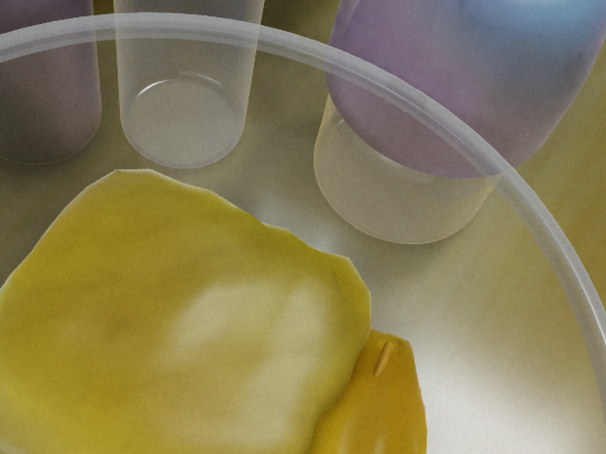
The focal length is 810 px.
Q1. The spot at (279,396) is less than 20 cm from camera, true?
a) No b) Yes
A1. b

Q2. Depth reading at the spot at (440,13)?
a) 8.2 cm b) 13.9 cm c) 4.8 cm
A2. b

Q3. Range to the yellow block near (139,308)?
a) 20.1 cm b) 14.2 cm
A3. b

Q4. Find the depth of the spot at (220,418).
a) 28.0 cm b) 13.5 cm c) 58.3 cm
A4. b

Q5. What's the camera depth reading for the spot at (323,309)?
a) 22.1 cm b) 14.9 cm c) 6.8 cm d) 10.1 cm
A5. b

